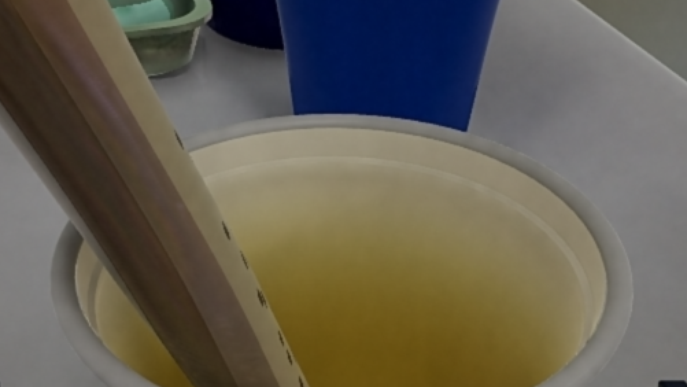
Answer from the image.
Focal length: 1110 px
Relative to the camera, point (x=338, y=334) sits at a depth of 188mm.
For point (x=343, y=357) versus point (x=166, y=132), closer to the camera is point (x=166, y=132).
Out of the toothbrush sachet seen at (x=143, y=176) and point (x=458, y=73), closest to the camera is the toothbrush sachet seen at (x=143, y=176).
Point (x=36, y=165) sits 118mm from the camera.
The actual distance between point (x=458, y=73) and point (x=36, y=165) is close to 190mm.
